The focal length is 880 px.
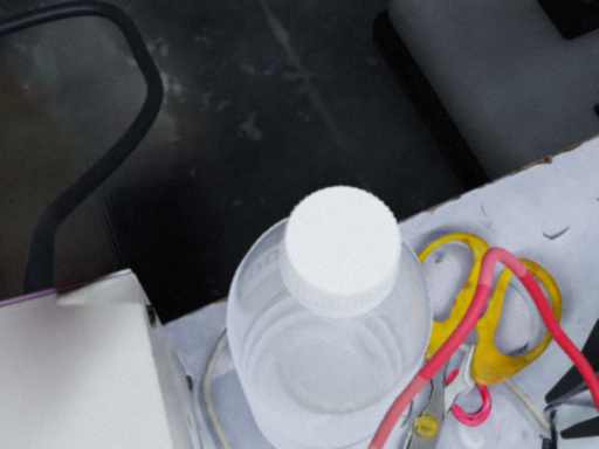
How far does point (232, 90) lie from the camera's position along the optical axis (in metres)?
1.308

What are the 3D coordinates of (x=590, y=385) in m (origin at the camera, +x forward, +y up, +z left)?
(0.319, -0.059, -0.106)

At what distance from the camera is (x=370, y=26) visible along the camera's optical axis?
135.4 centimetres

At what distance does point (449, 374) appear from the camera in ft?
1.381

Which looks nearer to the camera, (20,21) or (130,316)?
(130,316)

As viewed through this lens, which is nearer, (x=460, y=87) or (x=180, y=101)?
(x=460, y=87)

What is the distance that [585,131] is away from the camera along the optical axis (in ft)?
3.481

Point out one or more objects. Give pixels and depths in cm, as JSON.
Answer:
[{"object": "red cable", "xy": [509, 258], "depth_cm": 28.7}, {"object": "yellow scissors", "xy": [493, 365], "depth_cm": 41.5}, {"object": "pink rubber band", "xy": [486, 399], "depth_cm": 41.6}]

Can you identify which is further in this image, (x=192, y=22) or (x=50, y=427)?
(x=192, y=22)

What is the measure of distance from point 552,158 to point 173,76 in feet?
3.040

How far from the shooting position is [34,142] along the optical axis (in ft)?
4.172

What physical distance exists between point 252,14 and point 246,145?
22.6 cm

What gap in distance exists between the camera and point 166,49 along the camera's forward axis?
4.370ft

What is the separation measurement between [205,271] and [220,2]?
440 mm

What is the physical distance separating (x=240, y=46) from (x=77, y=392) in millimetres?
1118

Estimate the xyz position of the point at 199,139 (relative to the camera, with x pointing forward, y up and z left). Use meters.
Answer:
(1.278, 0.124, 0.146)

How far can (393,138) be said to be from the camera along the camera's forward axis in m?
1.284

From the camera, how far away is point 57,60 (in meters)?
1.322
